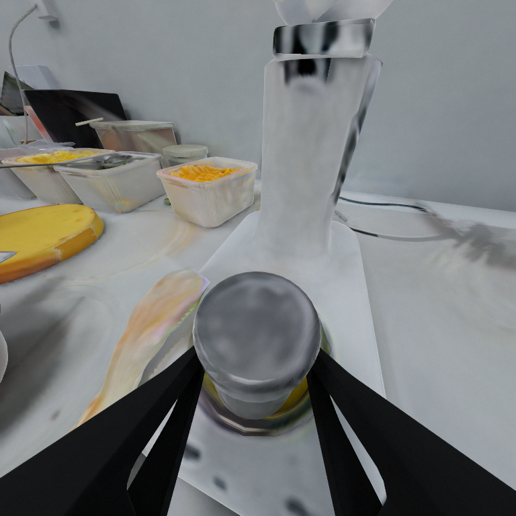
Robot, how far up or down in your own frame do you need to shift to line up with the white rectangular food tub at pixel column 224, row 191?
1: up by 10cm
2: down by 10cm
Answer: 1
How far into the scene is the white rectangular food tub at pixel column 224, row 191, counting from the camera?
1: 37cm
2: 67cm
3: 122cm
Answer: 1
What horizontal-and-vertical displacement aligns the gripper with the cream utensil at pixel column 186, row 281?
1: right by 7cm / up by 1cm
2: left by 7cm / up by 1cm
Answer: 2
How much does the wrist need to advance for the fingertips to be even with the cream utensil at pixel column 186, row 281?
1: 4cm
2: 7cm
Answer: 2
Give me the side offset to the white rectangular food tub at pixel column 224, row 191, measured from the fingertips.
1: right by 7cm
2: left by 7cm
Answer: 2
